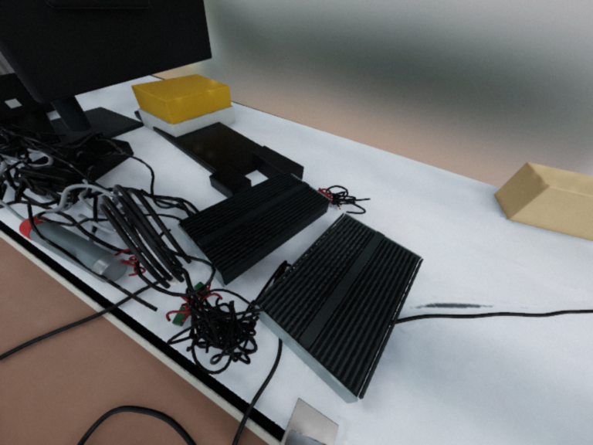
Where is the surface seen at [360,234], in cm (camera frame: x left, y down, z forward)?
(-11.0, 2.1, 36.5)

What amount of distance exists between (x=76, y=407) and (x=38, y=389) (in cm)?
4.8

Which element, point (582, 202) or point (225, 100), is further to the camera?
point (225, 100)

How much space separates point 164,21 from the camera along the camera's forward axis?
24.03 inches

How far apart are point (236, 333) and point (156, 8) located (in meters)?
0.847

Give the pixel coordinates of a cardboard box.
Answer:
(538, 199)

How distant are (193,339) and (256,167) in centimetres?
38.1

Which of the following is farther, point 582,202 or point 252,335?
point 582,202

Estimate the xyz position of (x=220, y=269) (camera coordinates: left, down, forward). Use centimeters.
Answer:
(10.3, 6.3, 28.7)

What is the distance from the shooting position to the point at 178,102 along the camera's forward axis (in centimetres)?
51.8

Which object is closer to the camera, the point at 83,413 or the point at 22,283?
the point at 83,413

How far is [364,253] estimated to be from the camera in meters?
0.326

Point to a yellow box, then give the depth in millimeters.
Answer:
[209,96], 579 millimeters

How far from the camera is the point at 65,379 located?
0.744 ft

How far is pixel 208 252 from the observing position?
1.013ft

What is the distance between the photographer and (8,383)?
220 millimetres

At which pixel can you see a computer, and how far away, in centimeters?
(334,297), 27.2 centimeters

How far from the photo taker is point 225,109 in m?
0.635

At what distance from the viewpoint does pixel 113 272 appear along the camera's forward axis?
290mm

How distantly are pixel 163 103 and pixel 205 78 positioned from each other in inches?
8.12

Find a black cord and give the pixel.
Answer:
(66,327)
